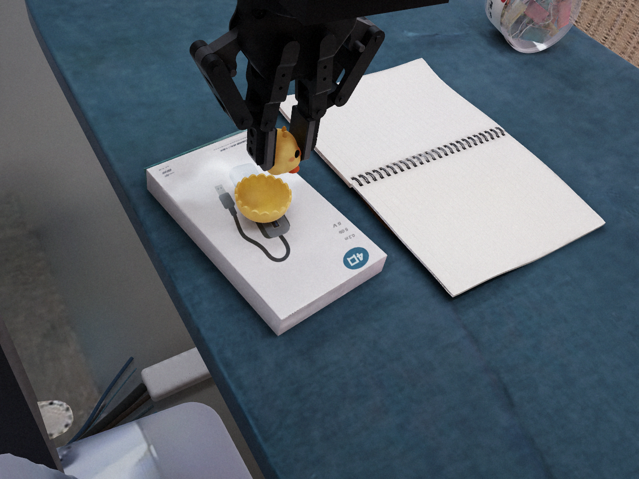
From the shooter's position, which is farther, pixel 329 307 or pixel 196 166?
pixel 196 166

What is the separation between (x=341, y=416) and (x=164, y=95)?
0.385m

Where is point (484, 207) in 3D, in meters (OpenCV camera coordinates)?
(0.154, -0.030, 0.553)

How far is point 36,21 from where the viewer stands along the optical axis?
2.209 ft

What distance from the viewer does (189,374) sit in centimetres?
120.9

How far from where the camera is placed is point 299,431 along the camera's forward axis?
392 millimetres

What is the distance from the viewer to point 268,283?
17.41 inches

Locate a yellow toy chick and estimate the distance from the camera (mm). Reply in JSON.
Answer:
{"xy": [287, 143], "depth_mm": 428}

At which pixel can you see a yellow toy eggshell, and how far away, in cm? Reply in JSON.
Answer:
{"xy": [259, 200], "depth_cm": 49.5}

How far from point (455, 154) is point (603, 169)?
0.174 meters

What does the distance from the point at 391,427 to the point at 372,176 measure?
9.55 inches

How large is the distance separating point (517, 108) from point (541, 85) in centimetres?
7.4

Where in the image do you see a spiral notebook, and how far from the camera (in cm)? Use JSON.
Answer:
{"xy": [414, 136], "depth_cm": 61.3}

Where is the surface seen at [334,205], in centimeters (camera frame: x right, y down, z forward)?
(1.3, -3.1, 54.1)

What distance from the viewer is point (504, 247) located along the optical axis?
524mm

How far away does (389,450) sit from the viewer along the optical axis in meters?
0.392

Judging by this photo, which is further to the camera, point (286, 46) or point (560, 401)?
point (560, 401)

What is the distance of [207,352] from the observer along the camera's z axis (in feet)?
1.418

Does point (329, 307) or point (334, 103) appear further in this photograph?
point (329, 307)

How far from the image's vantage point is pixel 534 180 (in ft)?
1.938
